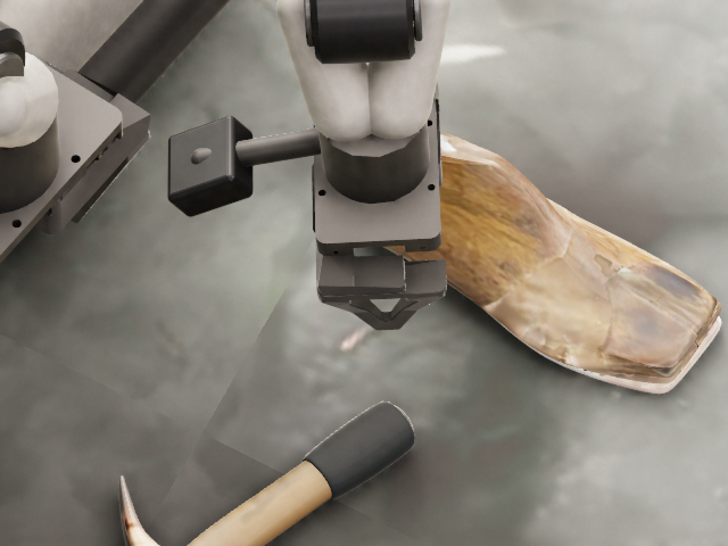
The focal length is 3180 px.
[INFO] line length the hammer located at (298, 490) to pixel (577, 243): 0.22 m
[INFO] pixel (61, 44)–pixel (463, 15) distance: 0.32 m
[INFO] pixel (400, 262) vs pixel (622, 68) closest: Pixel (400, 262)
[INFO] 3D dist pixel (113, 481) to pixel (622, 68): 0.43 m
[INFO] the hammer located at (298, 490) depth: 1.81 m
[INFO] pixel (191, 391) depth estimate: 1.87 m
